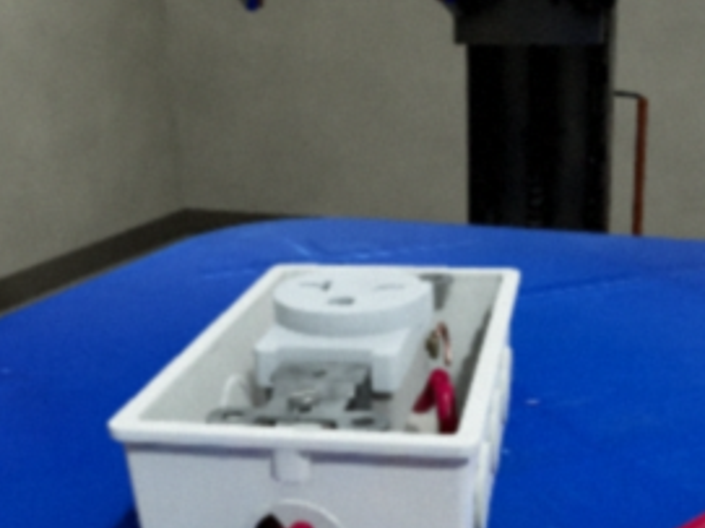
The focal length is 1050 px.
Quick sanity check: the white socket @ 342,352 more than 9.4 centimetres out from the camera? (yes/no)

yes

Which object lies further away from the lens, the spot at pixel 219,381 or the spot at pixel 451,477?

The spot at pixel 219,381 is further away.

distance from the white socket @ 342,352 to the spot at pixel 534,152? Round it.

Straight line: 85 centimetres.

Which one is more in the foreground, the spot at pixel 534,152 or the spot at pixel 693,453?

The spot at pixel 693,453, I think.

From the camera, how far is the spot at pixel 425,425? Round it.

The spot at pixel 425,425 sits about 29 centimetres away.

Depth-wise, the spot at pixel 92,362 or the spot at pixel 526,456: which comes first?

The nearer one is the spot at pixel 526,456.

